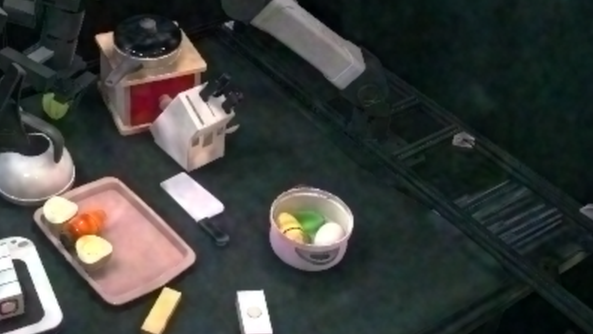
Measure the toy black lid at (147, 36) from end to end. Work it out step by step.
Physical span ≈ 11.3 cm
Edges: (112, 36), (182, 36)
Span in the image = 182 - 112 = 70 px
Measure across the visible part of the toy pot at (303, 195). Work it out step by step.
Physical span ≈ 11.2 cm
Edges: (269, 215), (347, 241)
Span in the image = √((347 - 269)² + (241 - 215)²) = 82 px
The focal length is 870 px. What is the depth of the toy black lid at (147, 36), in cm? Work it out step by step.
Distance = focal length · physical span / span in the image = 870 · 11.3 / 70 = 140.4 cm
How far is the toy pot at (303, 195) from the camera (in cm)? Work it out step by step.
Distance = focal length · physical span / span in the image = 870 · 11.2 / 82 = 118.8 cm
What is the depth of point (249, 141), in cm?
143.2
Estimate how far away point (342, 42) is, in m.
1.345
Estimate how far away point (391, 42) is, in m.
1.629
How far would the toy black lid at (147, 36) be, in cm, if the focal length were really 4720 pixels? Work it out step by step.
Distance = focal length · physical span / span in the image = 4720 · 11.3 / 70 = 761.9 cm
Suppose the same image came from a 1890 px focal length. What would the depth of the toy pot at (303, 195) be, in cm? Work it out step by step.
Distance = focal length · physical span / span in the image = 1890 · 11.2 / 82 = 258.1 cm
